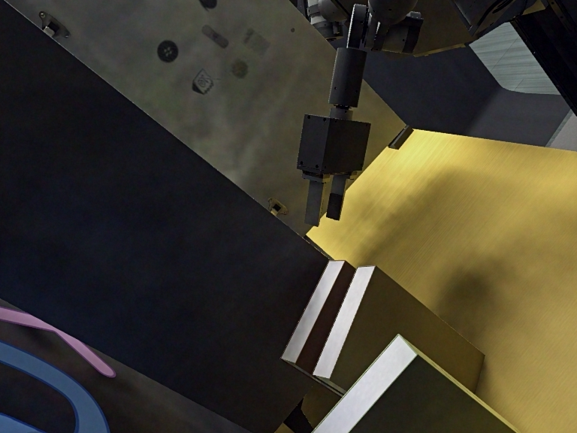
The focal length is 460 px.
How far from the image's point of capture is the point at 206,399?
2.423ft

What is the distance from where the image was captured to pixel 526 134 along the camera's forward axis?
2087mm

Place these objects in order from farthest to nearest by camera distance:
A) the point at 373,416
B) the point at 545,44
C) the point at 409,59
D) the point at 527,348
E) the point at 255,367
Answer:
the point at 409,59 → the point at 545,44 → the point at 255,367 → the point at 527,348 → the point at 373,416

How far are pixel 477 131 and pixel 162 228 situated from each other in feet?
6.753

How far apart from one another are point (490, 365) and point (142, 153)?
23.54 inches

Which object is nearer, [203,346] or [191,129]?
[203,346]

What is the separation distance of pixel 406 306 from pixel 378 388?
18.1cm

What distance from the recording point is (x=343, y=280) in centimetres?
66.7

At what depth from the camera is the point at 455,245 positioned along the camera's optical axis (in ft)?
2.998

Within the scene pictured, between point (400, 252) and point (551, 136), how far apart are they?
1356 mm

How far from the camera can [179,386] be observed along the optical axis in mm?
718

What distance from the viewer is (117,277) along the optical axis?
0.647 metres

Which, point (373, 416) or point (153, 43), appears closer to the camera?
point (373, 416)

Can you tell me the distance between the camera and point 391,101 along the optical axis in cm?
212.3

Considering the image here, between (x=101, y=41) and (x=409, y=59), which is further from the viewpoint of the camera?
(x=409, y=59)

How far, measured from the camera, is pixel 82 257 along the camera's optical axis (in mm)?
626

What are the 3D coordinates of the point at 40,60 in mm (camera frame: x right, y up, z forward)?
(-298, 188, 554)

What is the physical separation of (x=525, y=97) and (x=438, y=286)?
1762mm

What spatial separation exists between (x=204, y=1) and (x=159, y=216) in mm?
485

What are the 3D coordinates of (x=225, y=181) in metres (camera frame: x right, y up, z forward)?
(-0.090, 0.050, 0.658)

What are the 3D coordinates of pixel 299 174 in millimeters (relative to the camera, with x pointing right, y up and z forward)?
(25, 98, 1058)

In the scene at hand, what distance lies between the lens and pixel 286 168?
1.047 metres

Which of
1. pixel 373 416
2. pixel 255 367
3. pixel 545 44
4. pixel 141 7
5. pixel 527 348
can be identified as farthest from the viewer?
pixel 545 44
